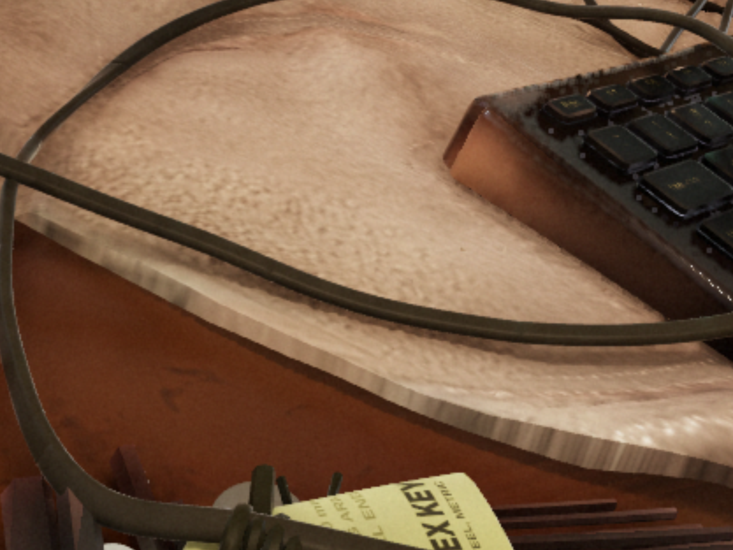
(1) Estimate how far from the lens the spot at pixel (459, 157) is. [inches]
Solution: 13.7 in
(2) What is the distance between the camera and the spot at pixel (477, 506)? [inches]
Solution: 8.8 in
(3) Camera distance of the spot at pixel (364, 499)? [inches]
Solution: 8.7 in
